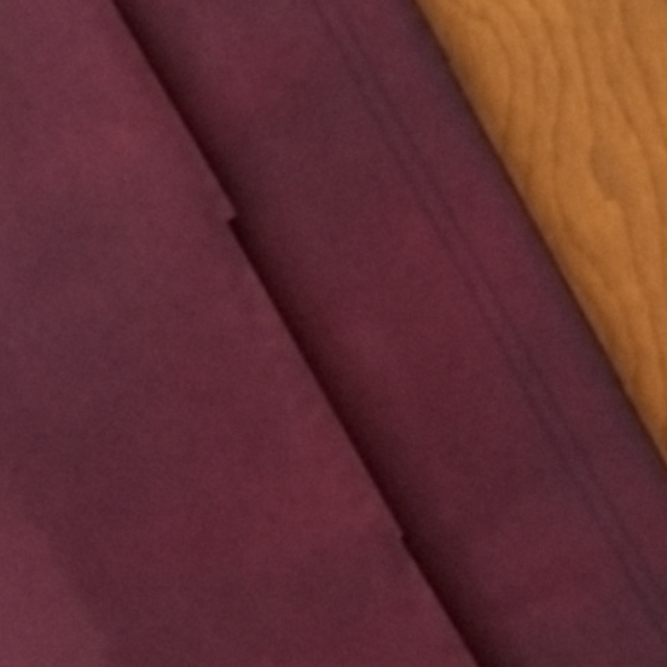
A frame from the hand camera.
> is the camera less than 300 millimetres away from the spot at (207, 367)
Yes.
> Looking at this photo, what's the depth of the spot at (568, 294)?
~173 millimetres.
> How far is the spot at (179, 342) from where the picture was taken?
~174 millimetres.
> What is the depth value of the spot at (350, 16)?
~165 millimetres.
